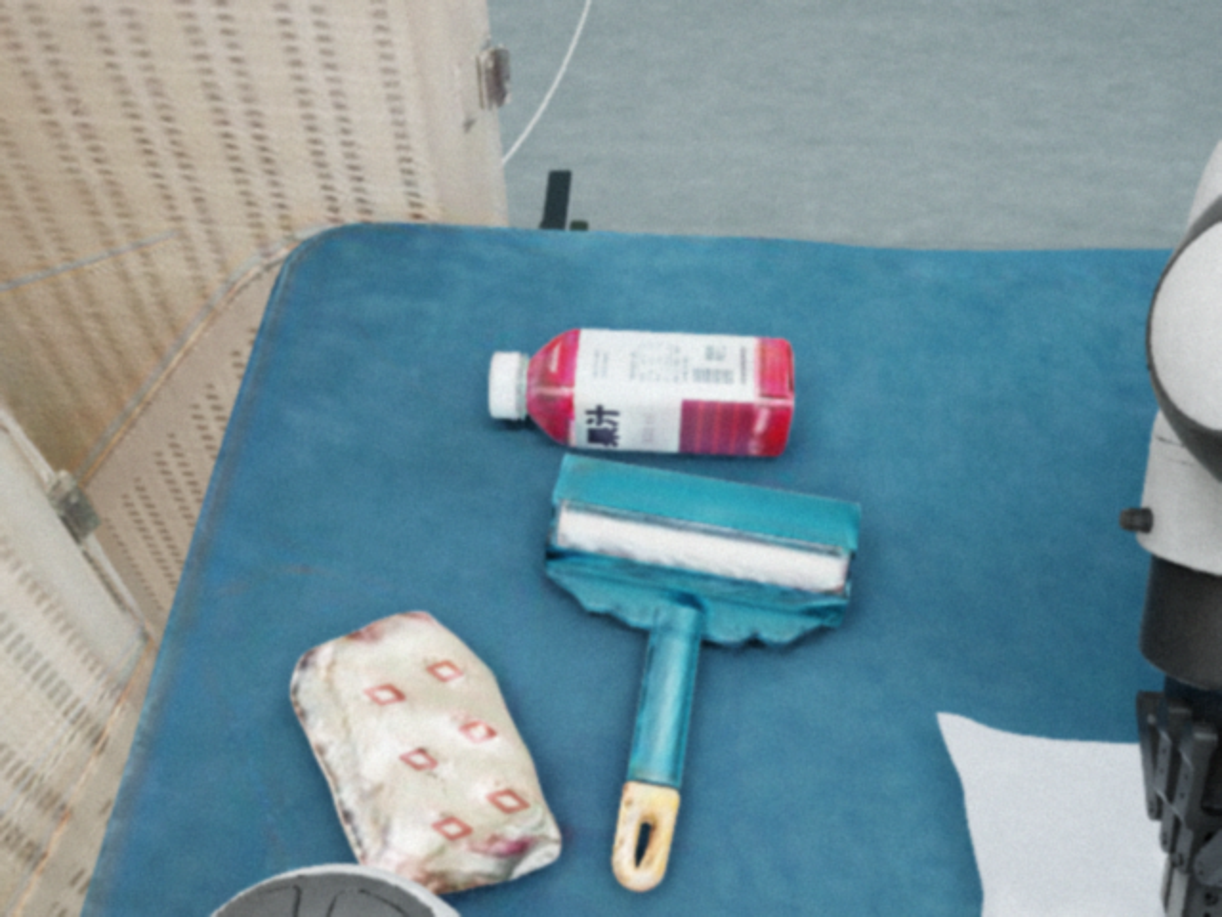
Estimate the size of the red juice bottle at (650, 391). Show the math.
Physical span: about 16.6 cm
Endpoints: (515, 385), (794, 398)
Span in the image = sqrt((794 - 515)^2 + (398 - 385)^2) = 279 px
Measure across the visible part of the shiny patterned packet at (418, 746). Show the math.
Physical span: about 14.4 cm
Endpoints: (368, 624), (475, 886)
Span in the image = sqrt((475 - 368)^2 + (886 - 624)^2) = 283 px
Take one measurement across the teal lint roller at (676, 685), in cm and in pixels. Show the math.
Physical span: about 21.7 cm
Endpoints: (642, 891), (712, 479)
Span in the image = sqrt((712 - 642)^2 + (891 - 479)^2) = 418 px
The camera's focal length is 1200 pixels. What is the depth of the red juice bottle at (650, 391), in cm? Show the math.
Depth = focal length * physical span / span in the image = 1200 * 16.6 / 279 = 71.4 cm
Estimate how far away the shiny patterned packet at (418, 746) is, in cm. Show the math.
Depth = focal length * physical span / span in the image = 1200 * 14.4 / 283 = 61.1 cm
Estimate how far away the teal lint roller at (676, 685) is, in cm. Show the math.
Depth = focal length * physical span / span in the image = 1200 * 21.7 / 418 = 62.3 cm
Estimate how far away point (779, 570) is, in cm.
64.7
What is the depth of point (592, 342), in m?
0.719
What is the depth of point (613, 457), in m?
0.739
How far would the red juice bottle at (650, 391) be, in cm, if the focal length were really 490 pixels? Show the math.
Depth = focal length * physical span / span in the image = 490 * 16.6 / 279 = 29.2 cm
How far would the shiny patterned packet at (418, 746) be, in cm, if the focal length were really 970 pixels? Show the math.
Depth = focal length * physical span / span in the image = 970 * 14.4 / 283 = 49.4 cm
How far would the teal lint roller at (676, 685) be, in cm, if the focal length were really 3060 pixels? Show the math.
Depth = focal length * physical span / span in the image = 3060 * 21.7 / 418 = 158.9 cm
